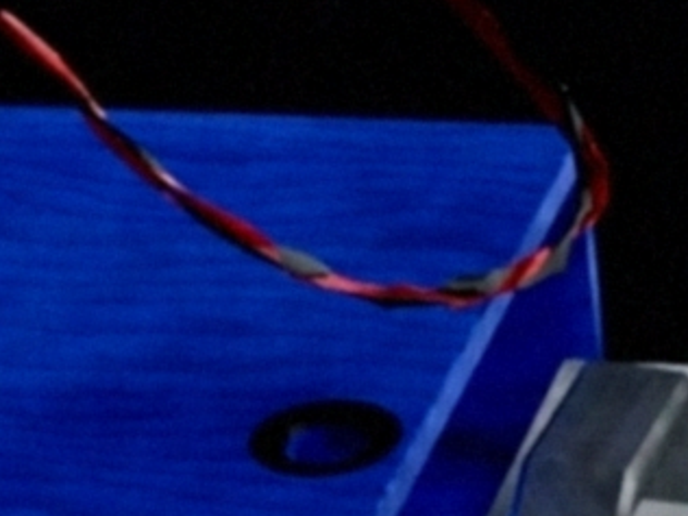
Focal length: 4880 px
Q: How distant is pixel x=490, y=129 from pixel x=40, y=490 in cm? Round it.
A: 9
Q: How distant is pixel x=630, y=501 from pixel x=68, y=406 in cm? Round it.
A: 6
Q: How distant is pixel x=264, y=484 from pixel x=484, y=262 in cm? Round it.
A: 5
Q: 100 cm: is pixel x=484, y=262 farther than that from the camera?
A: No
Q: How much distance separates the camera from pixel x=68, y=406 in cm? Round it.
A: 52
